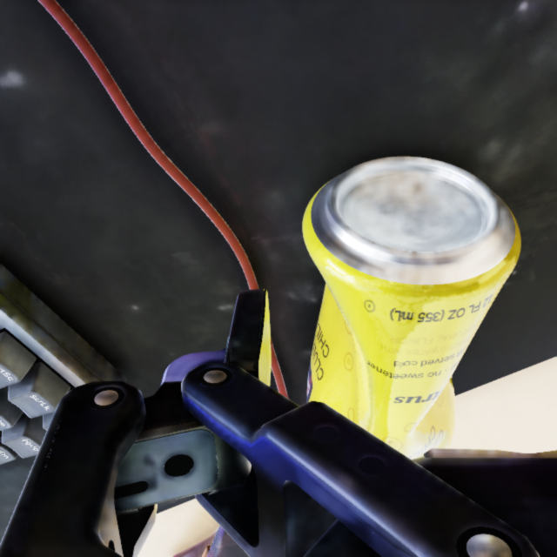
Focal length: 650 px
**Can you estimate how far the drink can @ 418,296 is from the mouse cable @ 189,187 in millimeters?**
92 mm

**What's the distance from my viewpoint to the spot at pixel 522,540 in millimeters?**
73 mm

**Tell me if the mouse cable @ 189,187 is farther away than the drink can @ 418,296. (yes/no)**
Yes

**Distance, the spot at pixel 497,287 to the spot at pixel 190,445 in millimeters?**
105 mm

